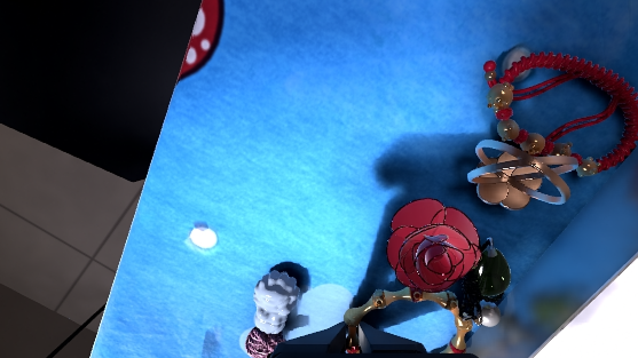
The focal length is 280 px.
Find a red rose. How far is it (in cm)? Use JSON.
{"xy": [438, 243], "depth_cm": 12.4}
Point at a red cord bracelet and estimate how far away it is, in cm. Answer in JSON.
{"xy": [528, 142], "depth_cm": 11.9}
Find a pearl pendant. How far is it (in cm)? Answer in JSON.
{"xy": [488, 317], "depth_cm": 14.8}
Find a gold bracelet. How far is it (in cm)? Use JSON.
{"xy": [450, 301], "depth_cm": 14.8}
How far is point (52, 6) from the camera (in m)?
0.437
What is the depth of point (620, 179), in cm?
12.7
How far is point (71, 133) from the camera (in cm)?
50.8
